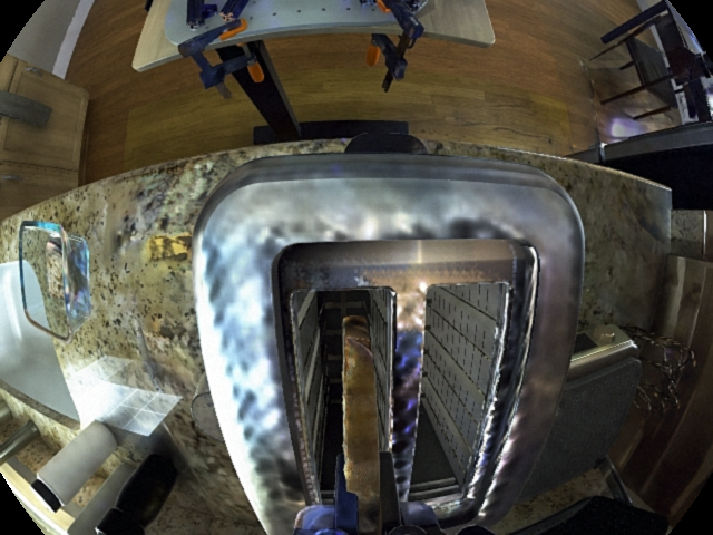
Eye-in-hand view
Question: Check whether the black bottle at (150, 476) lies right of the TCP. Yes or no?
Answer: No

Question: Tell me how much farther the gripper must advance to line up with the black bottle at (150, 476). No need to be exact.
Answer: 5 inches

